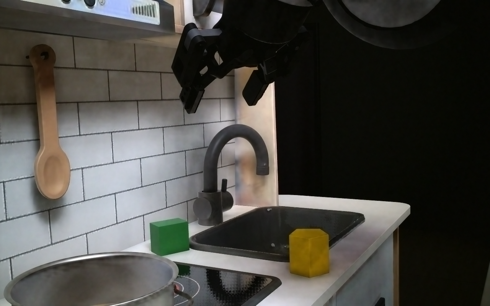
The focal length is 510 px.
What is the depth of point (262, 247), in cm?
80.6
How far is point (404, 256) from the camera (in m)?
2.315
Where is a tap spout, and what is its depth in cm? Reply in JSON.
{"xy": [256, 142], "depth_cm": 79.8}
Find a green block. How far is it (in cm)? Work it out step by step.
Location: (167, 238)
Opposite edges: (150, 238), (188, 235)
Apparent size = sqrt((188 - 150)^2 + (238 - 235)^2) = 38 px
Actual size: about 4.6 cm
Distance from the camera = focal length * actual size / apparent size = 510 * 4.6 / 38 = 61.7 cm
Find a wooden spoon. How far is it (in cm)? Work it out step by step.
Location: (50, 177)
Opposite edges: (44, 44), (53, 199)
Apparent size = sqrt((53 - 44)^2 + (199 - 44)^2) = 155 px
Actual size: about 15.0 cm
Distance from the camera = focal length * actual size / apparent size = 510 * 15.0 / 155 = 49.4 cm
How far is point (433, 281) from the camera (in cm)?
199.7
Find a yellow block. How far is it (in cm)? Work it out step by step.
Location: (306, 252)
Opposite edges: (308, 228), (309, 278)
Apparent size = sqrt((309 - 308)^2 + (278 - 228)^2) = 50 px
Actual size: about 5.3 cm
Distance from the camera = focal length * actual size / apparent size = 510 * 5.3 / 50 = 54.1 cm
